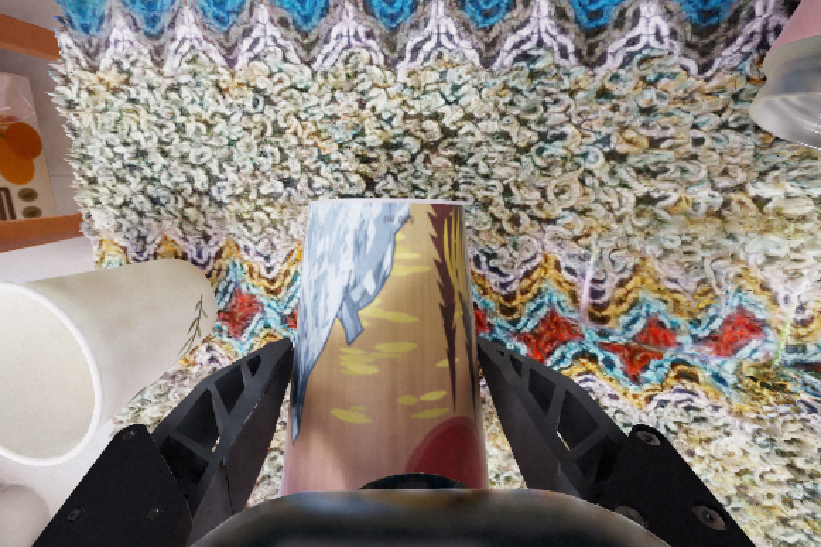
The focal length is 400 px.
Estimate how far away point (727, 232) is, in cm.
16.8
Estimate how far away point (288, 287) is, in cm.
21.6
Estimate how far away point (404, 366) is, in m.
0.117
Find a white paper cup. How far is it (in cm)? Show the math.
Location: (9, 393)
Edge pixels: (70, 274), (92, 439)
Span in the image = sqrt((92 - 70)^2 + (439 - 274)^2) = 166 px
Actual span: about 6.5 cm
Distance from the camera = focal length * actual span / span in the image = 400 * 6.5 / 166 = 15.7 cm
